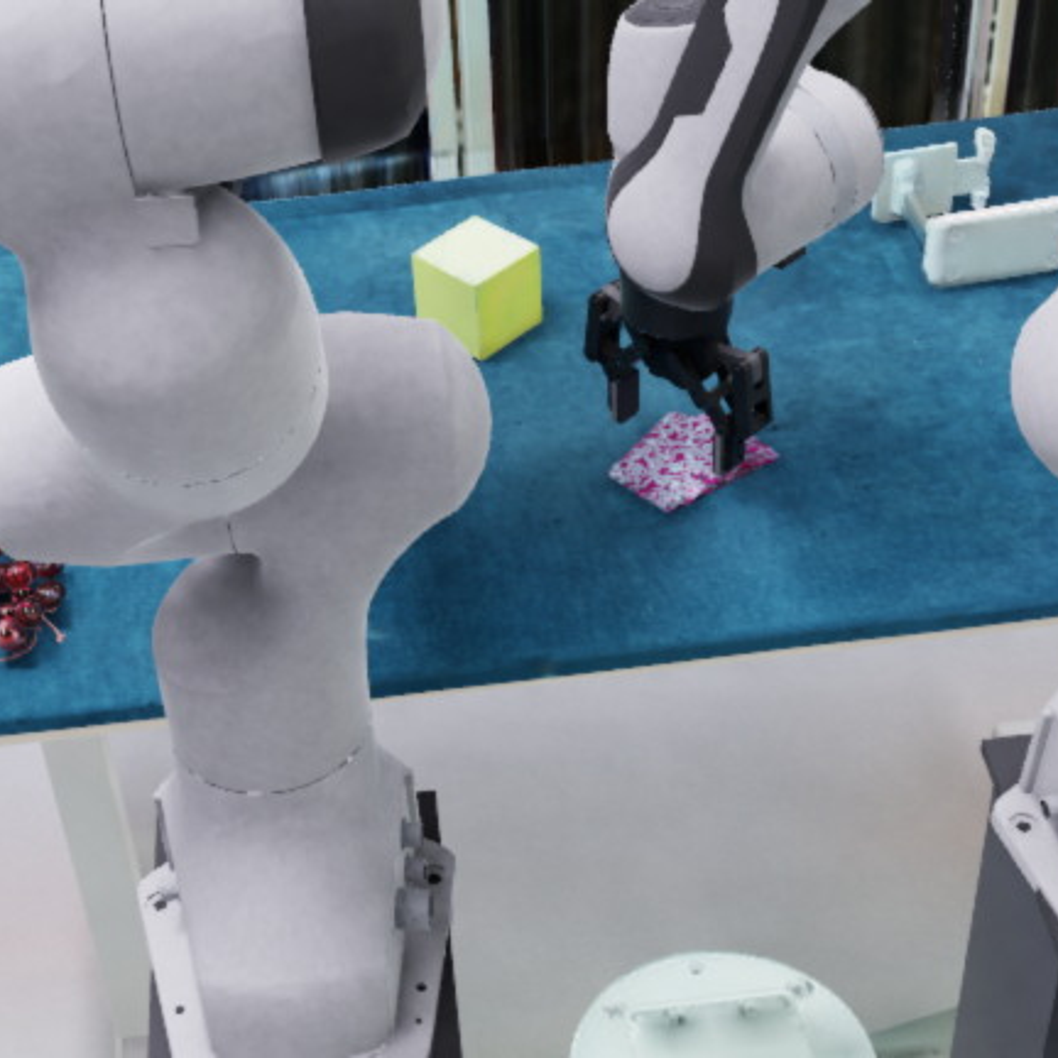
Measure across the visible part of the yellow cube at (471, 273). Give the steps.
Real size ≈ 9.7 cm
Endpoints: (444, 232), (514, 337)
Size in the image = √((514 − 444)² + (337 − 232)²) = 126 px
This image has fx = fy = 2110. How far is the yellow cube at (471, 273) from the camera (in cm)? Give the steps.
Distance = focal length × real size ÷ size in the image = 2110 × 9.7 ÷ 126 = 162.4 cm
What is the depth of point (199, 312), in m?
0.722
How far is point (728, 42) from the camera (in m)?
1.106
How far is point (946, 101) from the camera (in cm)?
222.4
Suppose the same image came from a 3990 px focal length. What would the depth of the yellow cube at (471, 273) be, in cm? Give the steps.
Distance = focal length × real size ÷ size in the image = 3990 × 9.7 ÷ 126 = 307.2 cm
